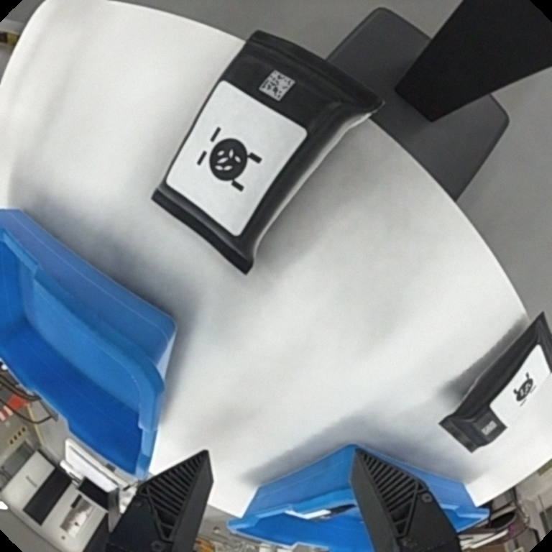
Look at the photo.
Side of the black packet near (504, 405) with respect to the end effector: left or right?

right

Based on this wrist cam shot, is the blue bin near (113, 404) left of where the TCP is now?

yep

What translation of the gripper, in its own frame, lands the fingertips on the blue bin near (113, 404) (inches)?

left 8.5 inches, down 2.6 inches and forward 5.3 inches

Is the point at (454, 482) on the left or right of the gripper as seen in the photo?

right

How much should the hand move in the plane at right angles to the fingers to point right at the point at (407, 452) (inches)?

right 5.8 inches and down 3.8 inches

